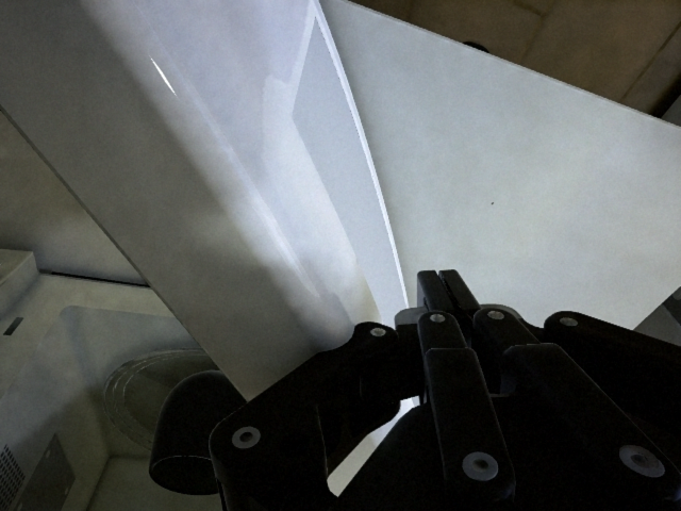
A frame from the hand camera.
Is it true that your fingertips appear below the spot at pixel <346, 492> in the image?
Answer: No.
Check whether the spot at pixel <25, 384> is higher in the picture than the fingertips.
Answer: No.
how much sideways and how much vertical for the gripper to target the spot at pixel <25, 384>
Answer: 13.3 inches to the left, 7.0 inches down.
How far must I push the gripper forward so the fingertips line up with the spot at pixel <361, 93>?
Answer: 9.5 inches.
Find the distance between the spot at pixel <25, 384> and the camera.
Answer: 15.7 inches.
